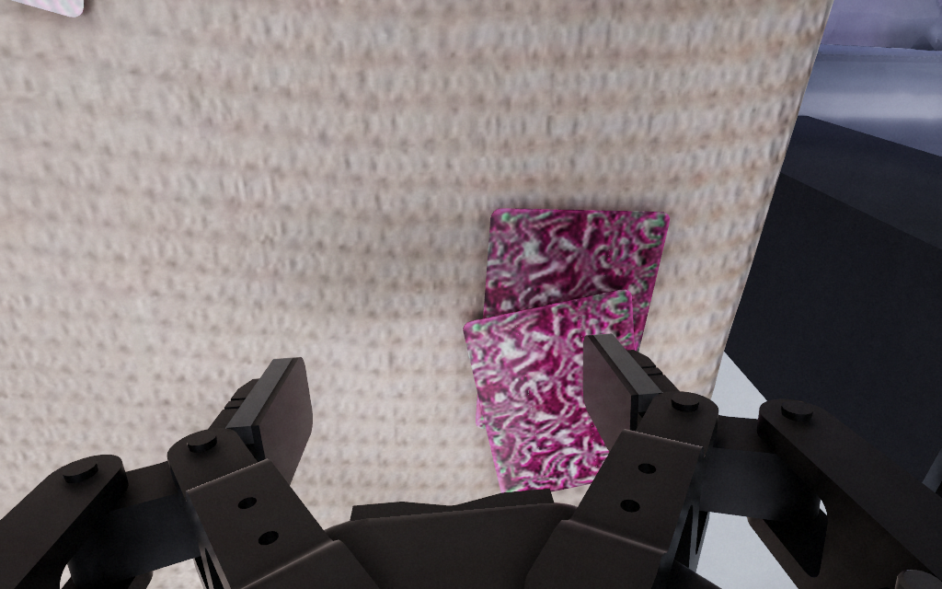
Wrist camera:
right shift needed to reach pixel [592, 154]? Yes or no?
yes
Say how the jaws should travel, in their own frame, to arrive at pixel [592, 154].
4.5 cm right, 5.7 cm up and 2.9 cm forward
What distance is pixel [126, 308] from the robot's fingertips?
10.7 cm
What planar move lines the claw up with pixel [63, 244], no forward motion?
11.2 cm left and 3.2 cm up
